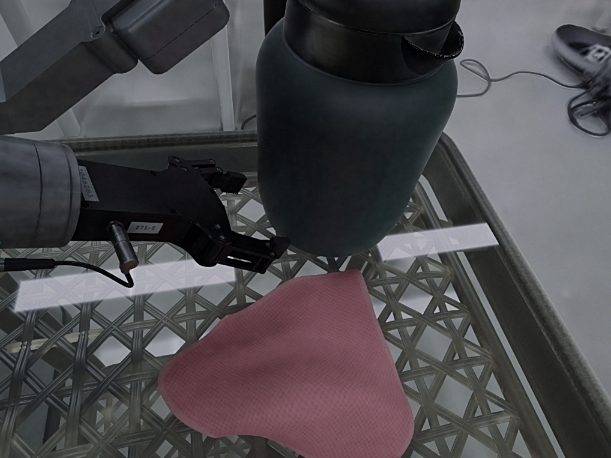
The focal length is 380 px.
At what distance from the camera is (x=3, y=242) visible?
0.596 ft

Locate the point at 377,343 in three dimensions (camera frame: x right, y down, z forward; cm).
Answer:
(5.4, 8.4, 28.4)

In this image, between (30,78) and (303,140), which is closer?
(30,78)

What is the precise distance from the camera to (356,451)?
0.787ft

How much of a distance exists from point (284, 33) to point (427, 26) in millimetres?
86

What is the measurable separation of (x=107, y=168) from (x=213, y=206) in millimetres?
71

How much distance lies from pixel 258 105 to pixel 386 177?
0.100m

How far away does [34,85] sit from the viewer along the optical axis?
0.150 metres

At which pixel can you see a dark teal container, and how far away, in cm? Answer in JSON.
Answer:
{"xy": [373, 132], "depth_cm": 22.3}

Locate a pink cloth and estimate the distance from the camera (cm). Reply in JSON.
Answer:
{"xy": [296, 370], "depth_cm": 24.5}

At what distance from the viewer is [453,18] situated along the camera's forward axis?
214mm

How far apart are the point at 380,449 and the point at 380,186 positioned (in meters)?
0.169

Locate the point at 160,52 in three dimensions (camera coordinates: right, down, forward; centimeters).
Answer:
(-5.9, -7.2, 15.6)

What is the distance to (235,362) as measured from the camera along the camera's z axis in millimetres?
265

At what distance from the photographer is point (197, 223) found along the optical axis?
24.8cm

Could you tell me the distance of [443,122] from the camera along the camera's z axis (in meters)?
0.245

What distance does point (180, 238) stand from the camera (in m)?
0.254

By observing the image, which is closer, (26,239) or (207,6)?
(207,6)

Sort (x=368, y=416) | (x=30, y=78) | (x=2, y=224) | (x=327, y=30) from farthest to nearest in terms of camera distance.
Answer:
(x=368, y=416)
(x=327, y=30)
(x=2, y=224)
(x=30, y=78)
